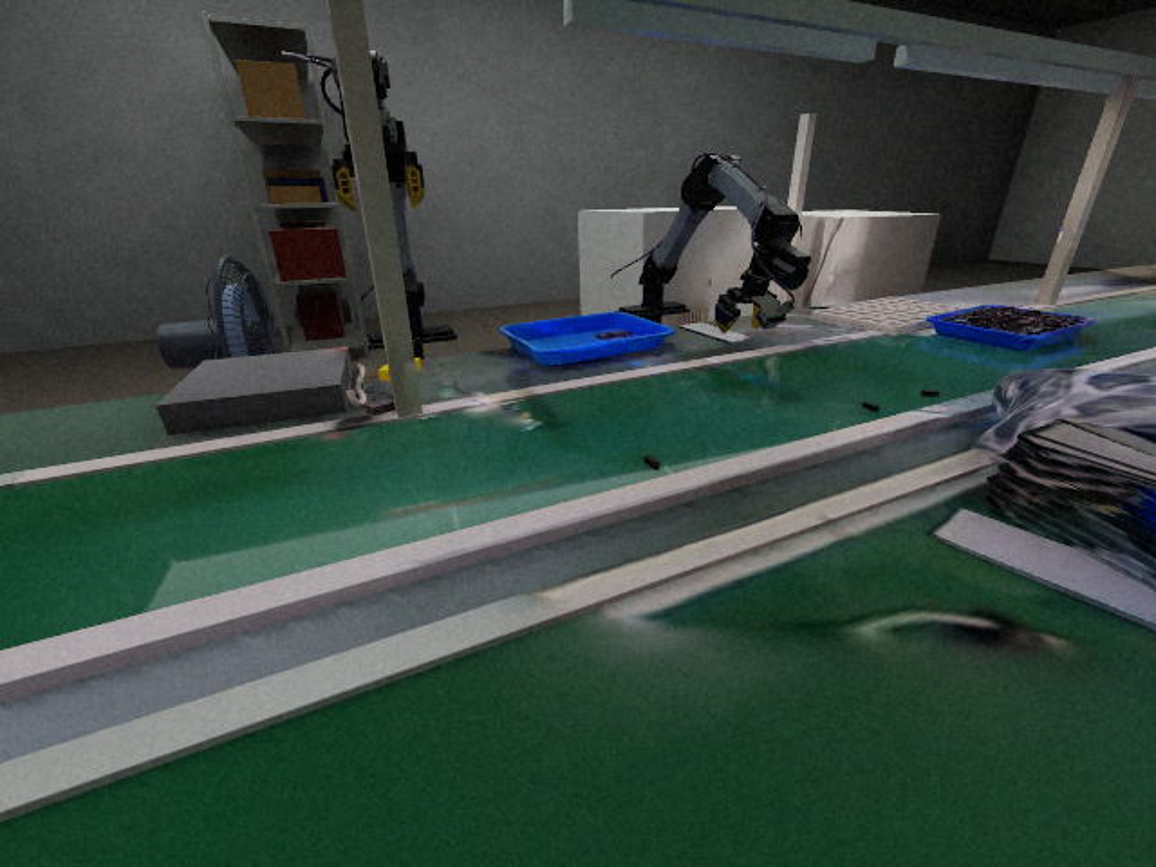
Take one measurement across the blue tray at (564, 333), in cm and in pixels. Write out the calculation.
Actual size ~ 38.0 cm
Edge pixels: (513, 347), (671, 327)
Size in the image = sqrt((671 - 513)**2 + (347 - 327)**2) = 159 px
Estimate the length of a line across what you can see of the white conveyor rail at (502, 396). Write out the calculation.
Actual size ~ 163.2 cm
Edge pixels: (16, 480), (877, 332)
Size in the image = sqrt((877 - 16)**2 + (480 - 332)**2) = 874 px
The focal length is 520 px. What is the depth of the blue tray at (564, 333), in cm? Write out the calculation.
Depth = focal length * actual size / size in the image = 520 * 38.0 / 159 = 124.3 cm
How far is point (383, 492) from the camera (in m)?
0.650
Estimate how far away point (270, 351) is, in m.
1.274
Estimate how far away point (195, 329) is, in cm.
122.0
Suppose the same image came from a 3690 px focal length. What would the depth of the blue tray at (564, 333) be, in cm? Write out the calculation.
Depth = focal length * actual size / size in the image = 3690 * 38.0 / 159 = 881.9 cm
